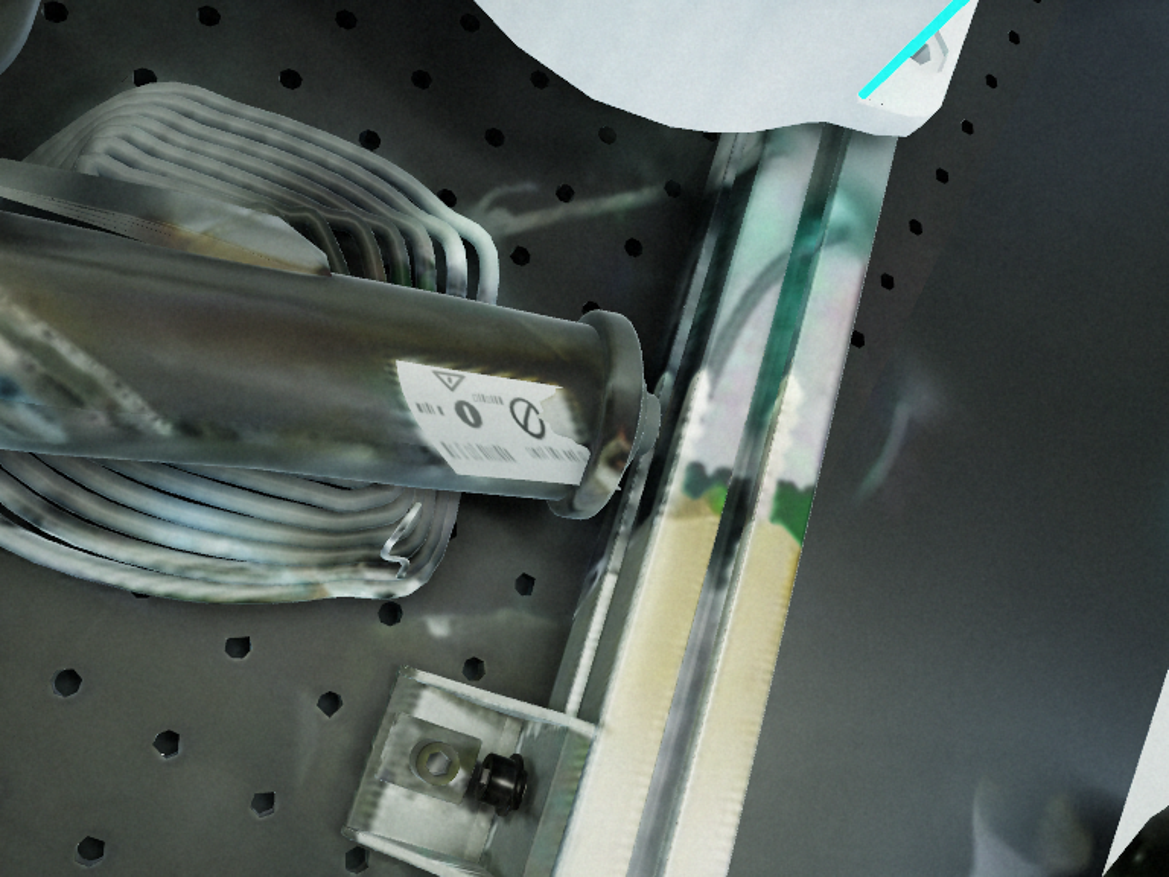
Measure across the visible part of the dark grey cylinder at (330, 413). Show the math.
Physical size ≈ 11.8 cm
Edges: (330, 133), (330, 598)
Apparent size = 598 - 133 = 465 px
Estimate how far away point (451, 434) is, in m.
0.206
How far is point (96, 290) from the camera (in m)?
0.182
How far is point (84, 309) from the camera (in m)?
0.180
